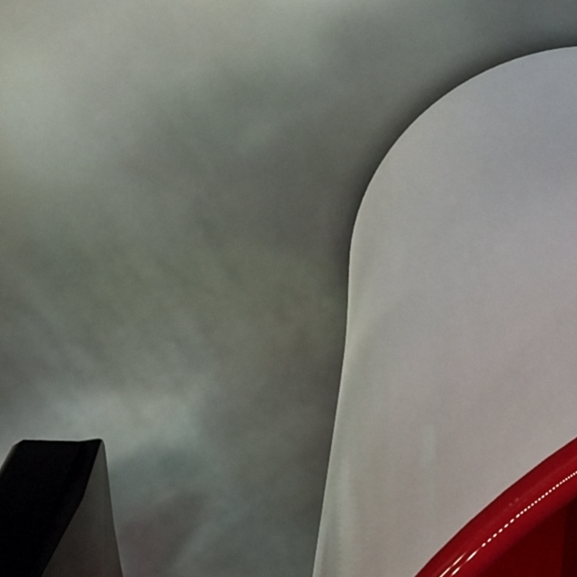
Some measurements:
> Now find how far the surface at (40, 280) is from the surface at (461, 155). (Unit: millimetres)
83 millimetres
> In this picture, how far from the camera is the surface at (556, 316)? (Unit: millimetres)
67 millimetres
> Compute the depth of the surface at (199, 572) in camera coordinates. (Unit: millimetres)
197 millimetres
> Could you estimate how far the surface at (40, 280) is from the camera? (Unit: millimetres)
173 millimetres
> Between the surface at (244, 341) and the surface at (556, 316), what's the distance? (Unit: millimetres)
113 millimetres
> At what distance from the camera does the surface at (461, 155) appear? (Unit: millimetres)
119 millimetres
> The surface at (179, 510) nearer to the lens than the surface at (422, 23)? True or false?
false
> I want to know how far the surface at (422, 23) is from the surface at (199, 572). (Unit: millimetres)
112 millimetres
